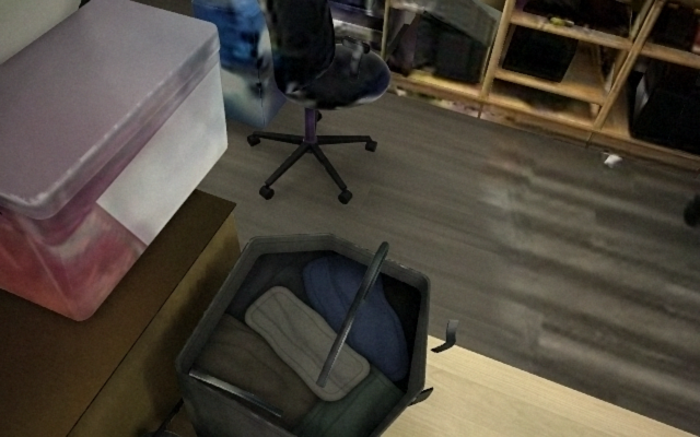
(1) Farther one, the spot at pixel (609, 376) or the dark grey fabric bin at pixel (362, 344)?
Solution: spot at pixel (609, 376)
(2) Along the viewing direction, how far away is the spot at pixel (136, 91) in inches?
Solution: 31.2
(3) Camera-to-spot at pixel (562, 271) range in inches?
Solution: 95.7
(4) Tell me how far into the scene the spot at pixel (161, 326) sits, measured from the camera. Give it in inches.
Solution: 36.9
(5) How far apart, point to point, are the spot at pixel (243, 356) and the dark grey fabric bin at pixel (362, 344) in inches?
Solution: 7.9
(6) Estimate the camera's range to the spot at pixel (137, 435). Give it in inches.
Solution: 38.7
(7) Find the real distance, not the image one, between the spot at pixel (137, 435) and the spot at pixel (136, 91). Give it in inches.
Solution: 23.9
